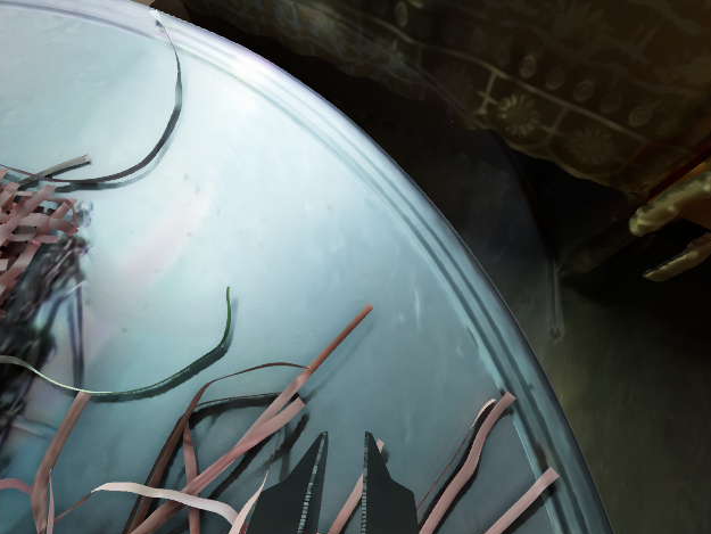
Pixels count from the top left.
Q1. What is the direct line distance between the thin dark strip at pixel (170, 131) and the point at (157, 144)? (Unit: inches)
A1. approx 0.6 inches

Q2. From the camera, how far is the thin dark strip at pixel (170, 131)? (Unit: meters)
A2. I'd say 0.285 meters.

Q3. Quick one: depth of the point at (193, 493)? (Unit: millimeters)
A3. It's roughly 191 millimeters from the lens.

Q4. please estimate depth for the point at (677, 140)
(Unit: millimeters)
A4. I'd say 628 millimeters.

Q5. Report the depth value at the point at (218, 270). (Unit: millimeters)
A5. 246 millimeters from the camera.

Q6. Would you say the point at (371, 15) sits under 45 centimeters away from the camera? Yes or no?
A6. No

